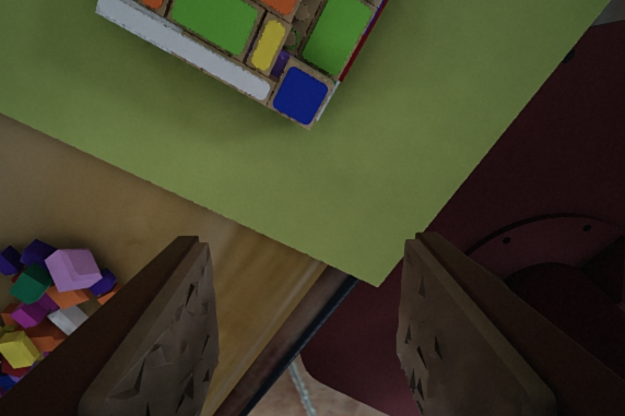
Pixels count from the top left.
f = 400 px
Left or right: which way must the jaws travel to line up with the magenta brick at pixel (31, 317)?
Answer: The side of the gripper that the magenta brick at pixel (31, 317) is on is the left.
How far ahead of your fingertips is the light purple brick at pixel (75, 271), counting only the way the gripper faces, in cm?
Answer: The approach-axis offset between the TCP and the light purple brick at pixel (75, 271) is 9.6 cm.
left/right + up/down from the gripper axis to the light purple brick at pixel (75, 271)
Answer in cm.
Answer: The in-plane displacement from the gripper axis to the light purple brick at pixel (75, 271) amounts to 9.9 cm to the left and 3.7 cm down.
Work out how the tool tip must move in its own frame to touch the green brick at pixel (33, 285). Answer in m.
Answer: In the end effector's frame, the offset from the fingertips to the green brick at pixel (33, 285) is 0.119 m to the left, 0.044 m down and 0.097 m forward.
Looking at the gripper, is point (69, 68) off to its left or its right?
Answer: With respect to the fingers, point (69, 68) is located on the left.
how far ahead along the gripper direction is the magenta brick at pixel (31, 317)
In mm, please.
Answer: Depth-wise, along the approach, the magenta brick at pixel (31, 317) lies in front of the fingers by 104 mm.
